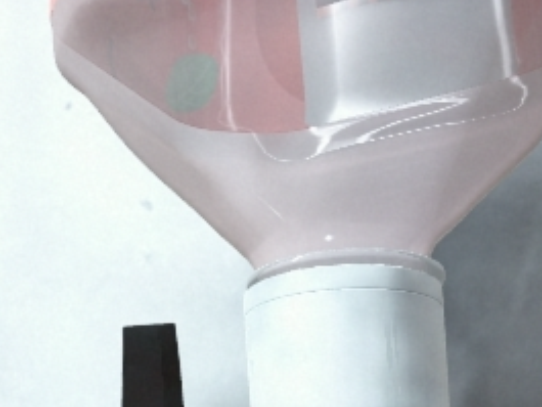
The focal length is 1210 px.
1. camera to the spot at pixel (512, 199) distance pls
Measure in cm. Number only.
23.5
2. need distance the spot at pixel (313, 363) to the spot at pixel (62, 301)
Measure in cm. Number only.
11.1
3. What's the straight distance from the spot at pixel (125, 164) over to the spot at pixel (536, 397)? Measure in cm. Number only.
11.0
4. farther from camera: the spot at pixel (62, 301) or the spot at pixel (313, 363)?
spot at pixel (62, 301)
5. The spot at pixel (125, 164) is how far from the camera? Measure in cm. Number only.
28.1
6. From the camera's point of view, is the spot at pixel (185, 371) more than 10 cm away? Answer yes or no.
Yes.
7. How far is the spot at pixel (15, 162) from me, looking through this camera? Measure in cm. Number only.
29.7
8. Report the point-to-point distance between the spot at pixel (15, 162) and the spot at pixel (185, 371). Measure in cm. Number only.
7.6
